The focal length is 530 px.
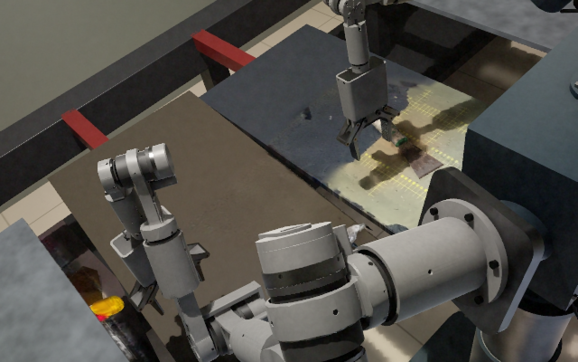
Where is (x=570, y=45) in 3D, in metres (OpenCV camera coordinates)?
(0.337, -0.162, 0.633)

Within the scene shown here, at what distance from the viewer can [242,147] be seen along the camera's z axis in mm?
1297

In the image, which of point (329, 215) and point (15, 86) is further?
point (15, 86)

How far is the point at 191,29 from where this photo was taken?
5.915 feet

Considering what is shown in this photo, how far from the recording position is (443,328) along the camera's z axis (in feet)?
5.384

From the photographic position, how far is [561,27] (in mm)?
1445

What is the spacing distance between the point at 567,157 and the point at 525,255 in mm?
109

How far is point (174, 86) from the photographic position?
1.817 metres

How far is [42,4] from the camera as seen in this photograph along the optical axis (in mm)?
2335

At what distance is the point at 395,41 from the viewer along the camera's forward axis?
270.4 cm

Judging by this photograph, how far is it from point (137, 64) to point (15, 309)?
0.880 m

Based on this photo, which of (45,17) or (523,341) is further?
(45,17)

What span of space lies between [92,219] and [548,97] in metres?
0.996

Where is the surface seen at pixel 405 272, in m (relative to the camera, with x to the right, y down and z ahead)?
(0.109, 0.086, 0.495)

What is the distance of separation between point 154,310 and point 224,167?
37.9cm

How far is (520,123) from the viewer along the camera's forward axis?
0.565m

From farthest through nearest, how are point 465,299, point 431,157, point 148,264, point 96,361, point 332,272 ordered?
point 431,157 → point 96,361 → point 148,264 → point 465,299 → point 332,272
